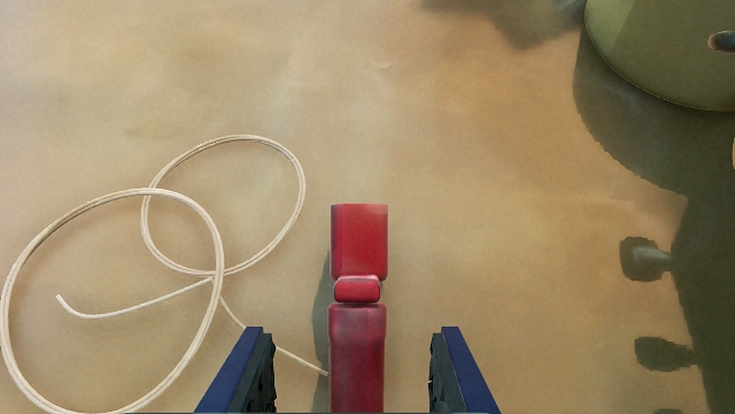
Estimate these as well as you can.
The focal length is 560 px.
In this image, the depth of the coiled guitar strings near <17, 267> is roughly 7 inches.
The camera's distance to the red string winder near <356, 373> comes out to 5 inches.
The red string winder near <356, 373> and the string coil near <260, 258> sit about 3 inches from each other.
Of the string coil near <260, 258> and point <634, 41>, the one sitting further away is point <634, 41>.
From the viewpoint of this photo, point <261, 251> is 8 inches away.
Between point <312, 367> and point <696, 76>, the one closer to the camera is point <312, 367>.
